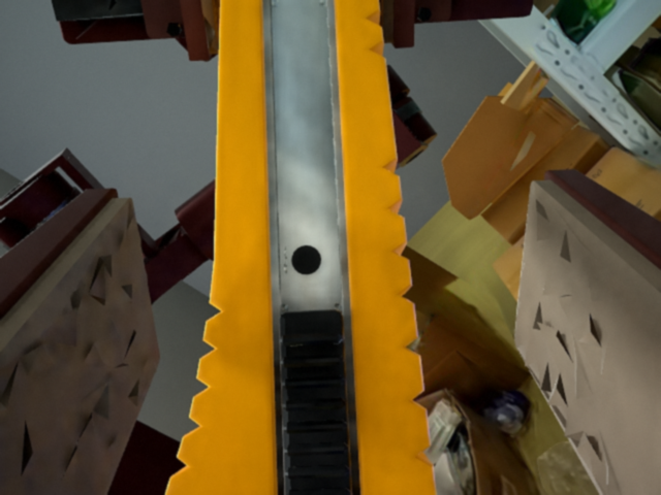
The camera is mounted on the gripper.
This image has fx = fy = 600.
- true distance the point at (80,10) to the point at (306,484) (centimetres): 15
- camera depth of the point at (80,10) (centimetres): 17
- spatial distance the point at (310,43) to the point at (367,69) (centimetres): 1
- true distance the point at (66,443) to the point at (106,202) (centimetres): 3
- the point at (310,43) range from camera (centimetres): 10
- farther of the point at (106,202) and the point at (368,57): point at (368,57)
